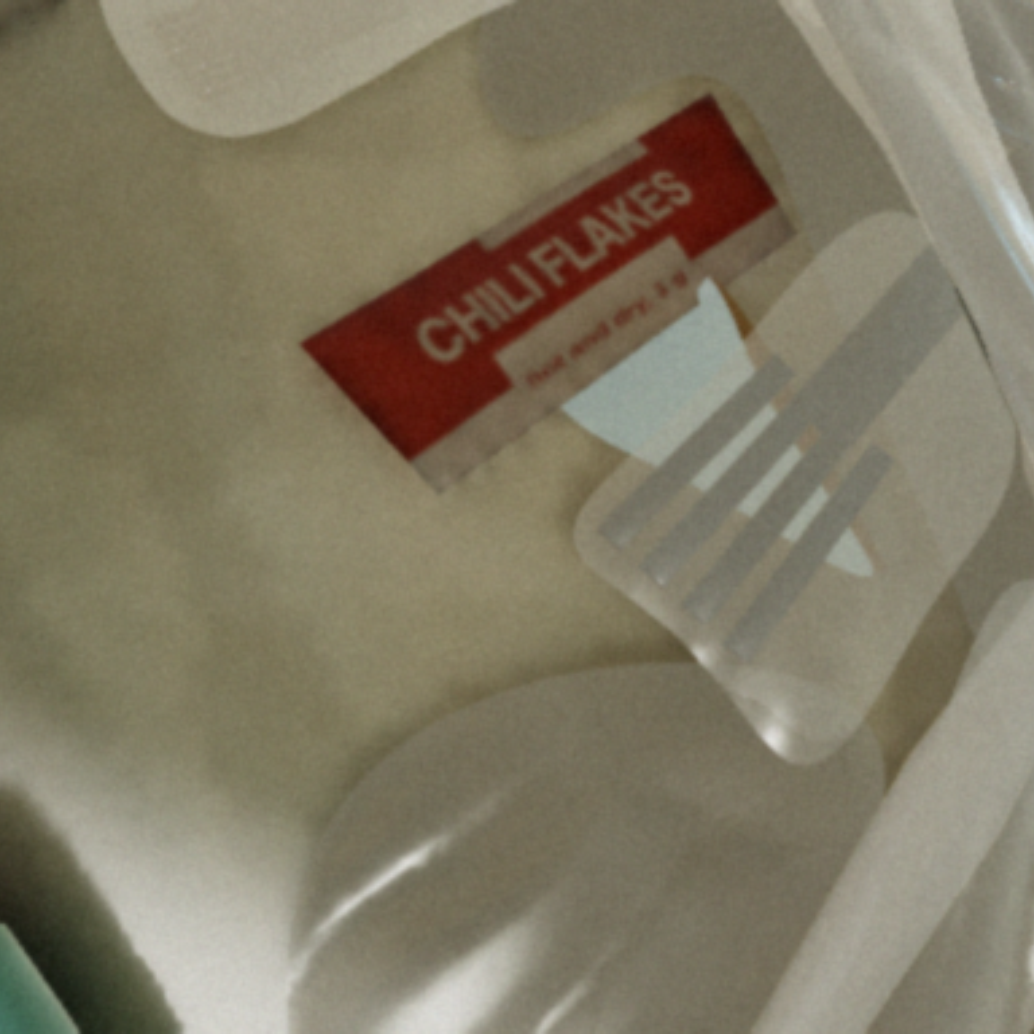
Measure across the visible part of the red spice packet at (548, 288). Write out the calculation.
Actual size ≈ 2.4 cm
Opposite edges: (505, 218), (602, 373)
Size in the image = √((602 - 505)² + (373 - 218)²) = 183 px
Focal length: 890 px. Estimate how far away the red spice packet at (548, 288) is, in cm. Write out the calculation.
Distance from the camera = focal length · actual size / size in the image = 890 · 2.4 / 183 = 11.7 cm
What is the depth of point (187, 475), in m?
0.10
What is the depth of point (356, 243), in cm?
11.2
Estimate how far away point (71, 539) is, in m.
0.10
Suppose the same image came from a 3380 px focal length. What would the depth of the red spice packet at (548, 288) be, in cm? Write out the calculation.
Distance from the camera = focal length · actual size / size in the image = 3380 · 2.4 / 183 = 44.3 cm
